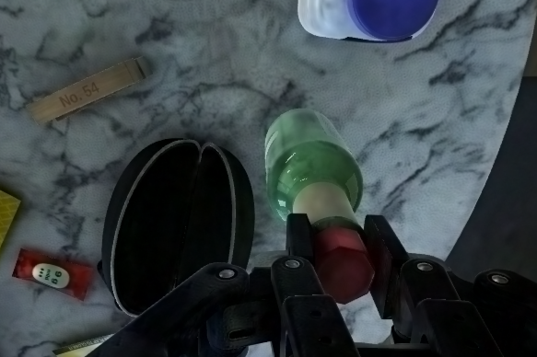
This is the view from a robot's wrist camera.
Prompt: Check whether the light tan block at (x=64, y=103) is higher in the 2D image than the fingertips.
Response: Yes.

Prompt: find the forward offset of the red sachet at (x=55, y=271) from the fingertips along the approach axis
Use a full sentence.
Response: The gripper's remaining advance to be level with the red sachet at (x=55, y=271) is 20.1 cm.

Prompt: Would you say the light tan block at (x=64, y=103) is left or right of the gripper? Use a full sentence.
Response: In this image, the light tan block at (x=64, y=103) sits on the gripper's left.

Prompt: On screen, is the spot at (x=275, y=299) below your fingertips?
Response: Yes.

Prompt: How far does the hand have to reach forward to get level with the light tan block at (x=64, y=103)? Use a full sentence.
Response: In the gripper's forward direction, the gap from the tips to the light tan block at (x=64, y=103) measures 15.6 cm.

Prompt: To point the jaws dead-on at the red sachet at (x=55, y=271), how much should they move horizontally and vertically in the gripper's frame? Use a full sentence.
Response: The alignment correction needed for the red sachet at (x=55, y=271) in the end effector's frame is 21.3 cm left and 13.3 cm down.

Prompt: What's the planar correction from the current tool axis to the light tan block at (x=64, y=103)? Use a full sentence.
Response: In the gripper frame, pointing the fingers straight at the light tan block at (x=64, y=103) calls for a shift of 16.0 cm left and 2.4 cm up.

